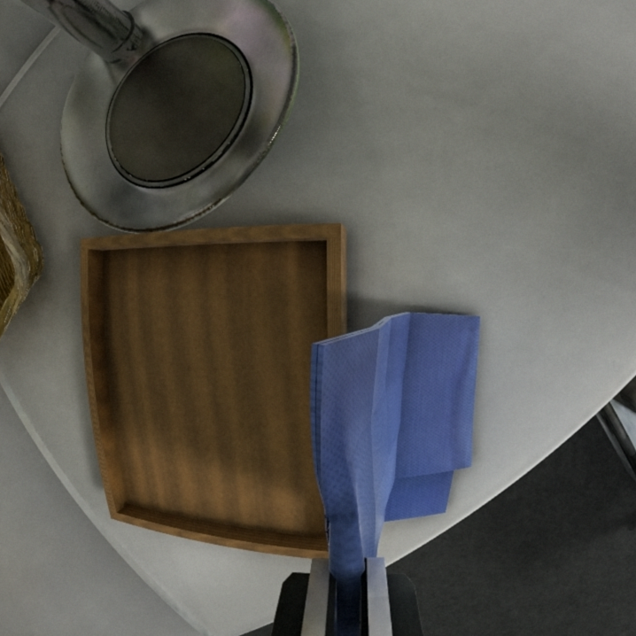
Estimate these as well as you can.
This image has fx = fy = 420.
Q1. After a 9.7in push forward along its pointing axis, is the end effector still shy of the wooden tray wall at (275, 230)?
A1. no

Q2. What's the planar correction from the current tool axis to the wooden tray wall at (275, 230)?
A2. left by 1.7in / up by 4.4in

